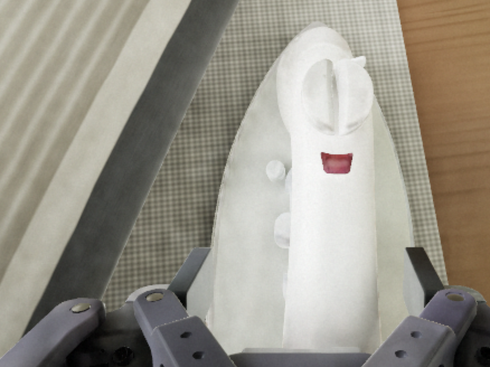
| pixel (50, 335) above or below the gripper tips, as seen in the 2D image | below |
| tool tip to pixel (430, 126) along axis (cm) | 13.7 |
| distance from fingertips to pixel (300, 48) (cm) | 11.0 |
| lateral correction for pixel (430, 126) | right |
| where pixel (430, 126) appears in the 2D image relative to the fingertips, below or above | above |
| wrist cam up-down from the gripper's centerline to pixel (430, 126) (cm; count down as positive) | -3.4 |
